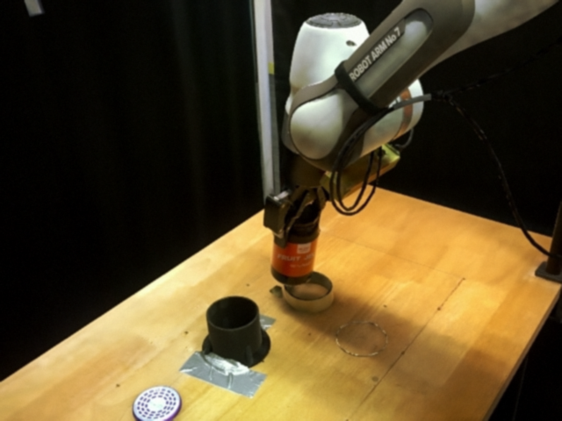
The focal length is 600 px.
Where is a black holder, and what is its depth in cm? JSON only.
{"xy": [248, 338], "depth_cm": 88.3}
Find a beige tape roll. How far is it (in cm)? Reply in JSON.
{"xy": [313, 308], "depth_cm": 99.1}
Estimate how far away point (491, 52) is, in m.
1.11
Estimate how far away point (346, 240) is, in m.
1.18
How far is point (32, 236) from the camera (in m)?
1.11
